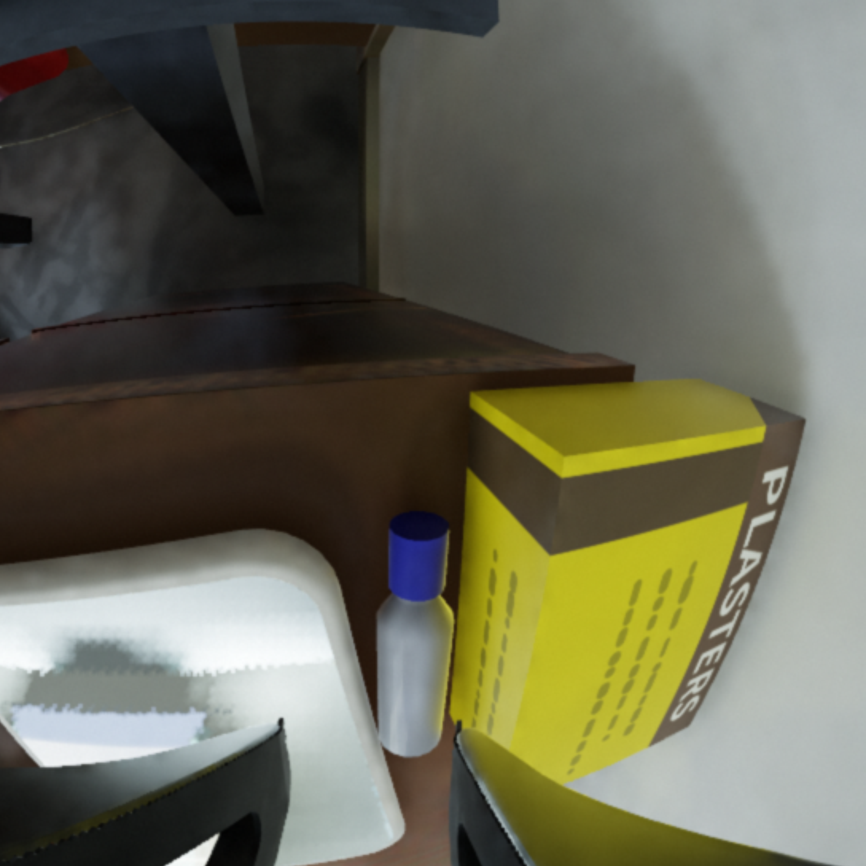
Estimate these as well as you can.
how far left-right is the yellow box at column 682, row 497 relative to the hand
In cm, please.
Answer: The horizontal offset in the image from the tool tip to the yellow box at column 682, row 497 is 7.8 centimeters right.
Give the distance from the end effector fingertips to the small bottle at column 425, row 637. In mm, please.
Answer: From the end effector fingertips to the small bottle at column 425, row 637 it is 74 millimeters.
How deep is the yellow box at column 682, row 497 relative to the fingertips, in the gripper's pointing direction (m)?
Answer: The approach depth from the fingertips to the yellow box at column 682, row 497 is about 0.042 meters.
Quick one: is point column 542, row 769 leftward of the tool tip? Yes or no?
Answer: no
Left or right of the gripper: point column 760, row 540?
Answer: With respect to the fingers, point column 760, row 540 is located on the right.
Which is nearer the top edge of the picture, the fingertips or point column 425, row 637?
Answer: Point column 425, row 637 is nearer the top of the picture than the fingertips.
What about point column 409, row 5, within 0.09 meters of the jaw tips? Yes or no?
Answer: no
